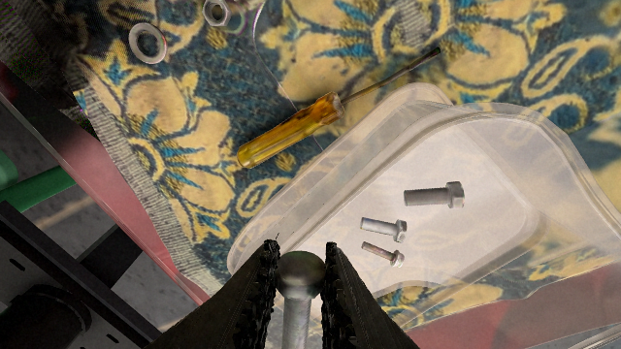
The forward offset of the yellow screwdriver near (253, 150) from the gripper's fingertips along the tool axis is 10.9 cm.
The TCP reaches the flange bolt near (397, 259) after a tool-frame translation of 6.8 cm right, 10.0 cm down and 9.9 cm forward.
I can touch the large ring washer with my fingertips by moving 11.0 cm left, 4.5 cm up and 12.8 cm forward.
Depth-wise, along the approach, the hex bolt near (397, 227) lies in front of the fingers by 10.4 cm.
Seen from the wrist camera, the large hex bolt near (432, 197) is offset from the fingertips by 8.5 cm right.
Laterally, the yellow screwdriver lies away from the gripper tips by 3.9 cm left.
Depth-wise, along the approach, the large hex bolt near (432, 197) lies in front of the fingers by 10.3 cm.
